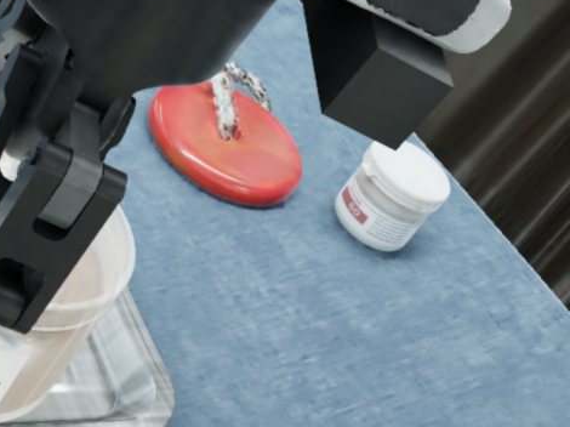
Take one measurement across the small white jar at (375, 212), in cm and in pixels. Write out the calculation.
True size ≈ 4.8 cm
Endpoints: (342, 188), (409, 237)
Size in pixels = sqrt((409 - 342)^2 + (237 - 188)^2) = 83 px
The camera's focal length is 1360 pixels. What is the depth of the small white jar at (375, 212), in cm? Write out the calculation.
Depth = focal length * true size / size in pixels = 1360 * 4.8 / 83 = 78.7 cm
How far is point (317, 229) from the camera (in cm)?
77.3
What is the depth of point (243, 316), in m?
0.686
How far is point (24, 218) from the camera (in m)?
0.360
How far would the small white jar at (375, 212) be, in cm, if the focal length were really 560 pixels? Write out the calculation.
Depth = focal length * true size / size in pixels = 560 * 4.8 / 83 = 32.4 cm
